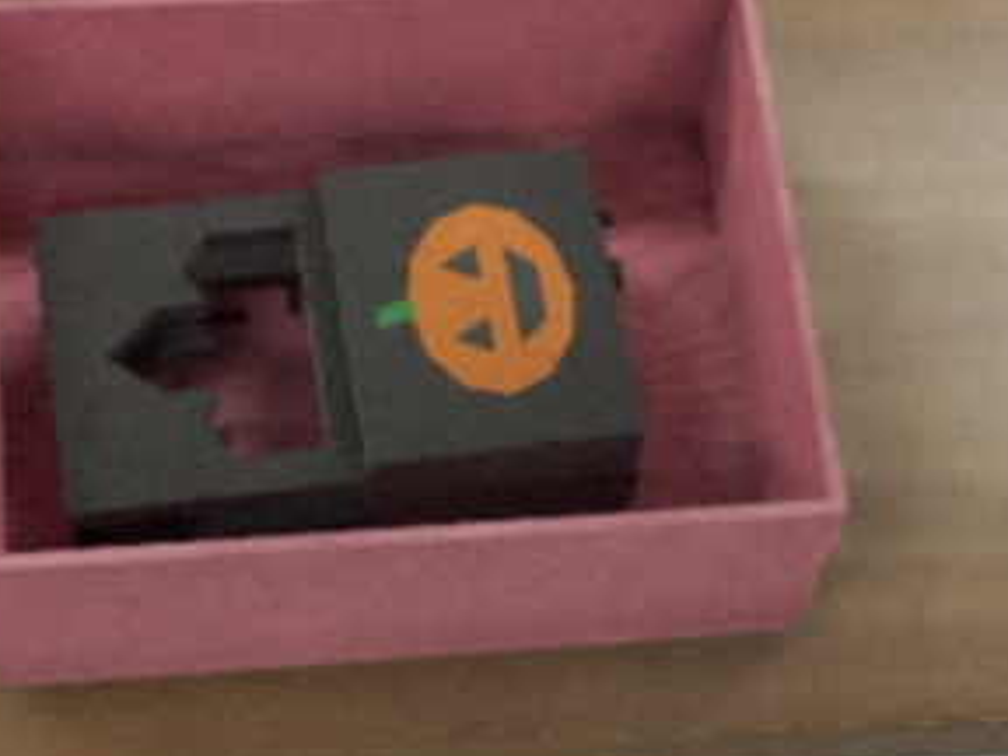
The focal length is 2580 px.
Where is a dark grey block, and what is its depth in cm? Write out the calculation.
Position in the image: (411, 302)
Edge pixels: (49, 373), (619, 306)
Apparent size = sqrt((619 - 49)^2 + (373 - 306)^2) = 574 px
True size ≈ 10.8 cm
Depth = focal length * true size / apparent size = 2580 * 10.8 / 574 = 48.5 cm
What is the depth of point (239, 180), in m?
0.539
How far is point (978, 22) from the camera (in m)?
0.583
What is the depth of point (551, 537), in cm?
45.9
